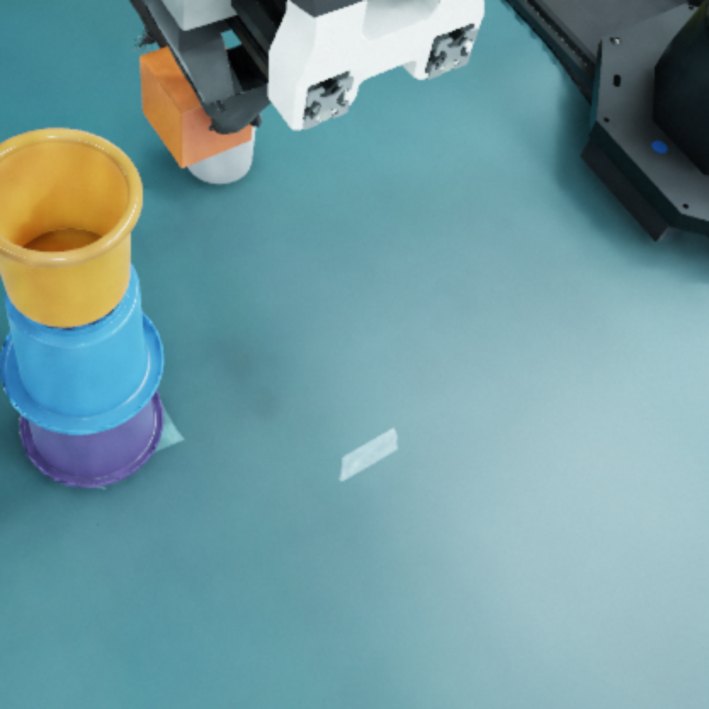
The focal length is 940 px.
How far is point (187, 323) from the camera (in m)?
0.549
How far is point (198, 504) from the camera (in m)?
0.495
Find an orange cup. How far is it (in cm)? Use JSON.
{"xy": [75, 230], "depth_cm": 39.3}
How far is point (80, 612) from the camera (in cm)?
45.8
